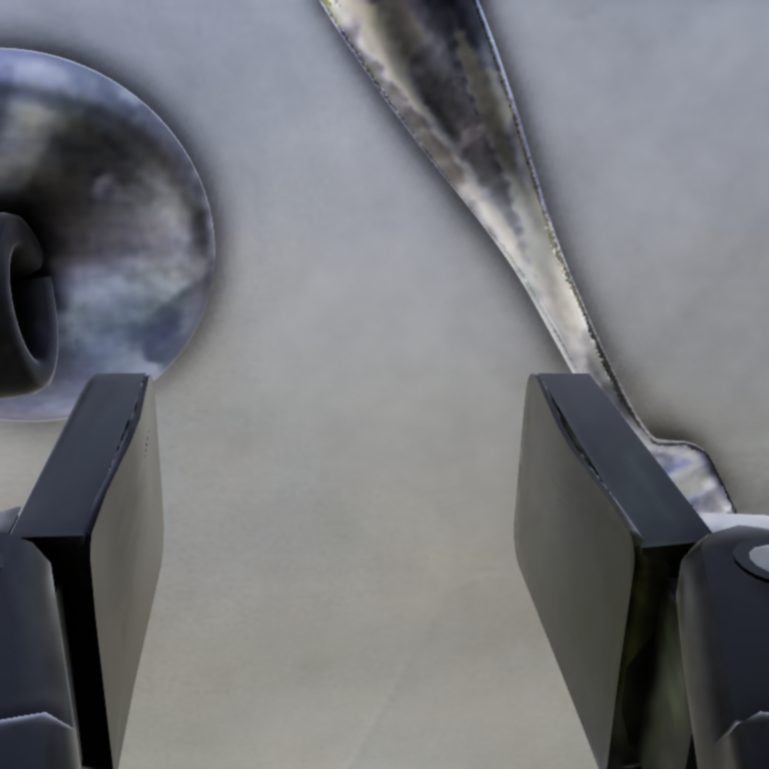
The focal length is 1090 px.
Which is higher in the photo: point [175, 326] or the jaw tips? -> Point [175, 326] is higher in the photo.
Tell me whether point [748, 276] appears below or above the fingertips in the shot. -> In the shot, point [748, 276] is above the fingertips.
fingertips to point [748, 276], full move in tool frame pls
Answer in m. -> Go 0.092 m right, 0.011 m down and 0.114 m forward.
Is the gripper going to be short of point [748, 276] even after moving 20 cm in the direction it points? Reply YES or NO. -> NO
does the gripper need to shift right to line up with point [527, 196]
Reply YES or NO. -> YES
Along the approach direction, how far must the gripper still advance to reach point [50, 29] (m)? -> 0.103 m ahead.
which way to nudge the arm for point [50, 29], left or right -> Going by the photo, left.
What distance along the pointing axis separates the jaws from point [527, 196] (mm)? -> 99 mm from the fingertips.
